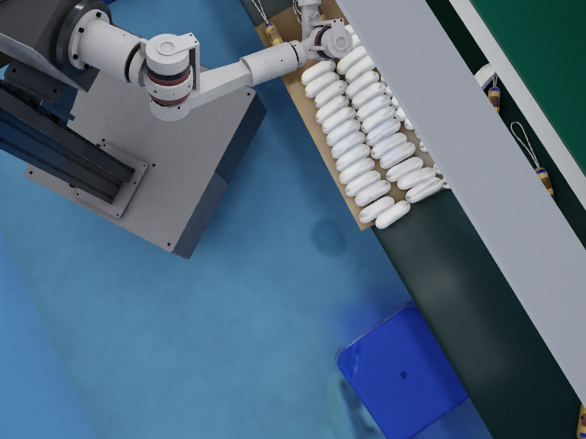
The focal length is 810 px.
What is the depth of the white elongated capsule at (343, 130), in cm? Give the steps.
Actual span ≈ 9.7 cm
Edge pixels: (326, 142), (359, 121)
Span in the image = √((359 − 326)² + (142 − 121)²) = 39 px
Depth = focal length × actual span / span in the image = 810 × 9.7 / 39 = 201.5 cm
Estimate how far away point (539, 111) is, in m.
1.436
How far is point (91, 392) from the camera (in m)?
2.805
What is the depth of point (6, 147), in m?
1.839
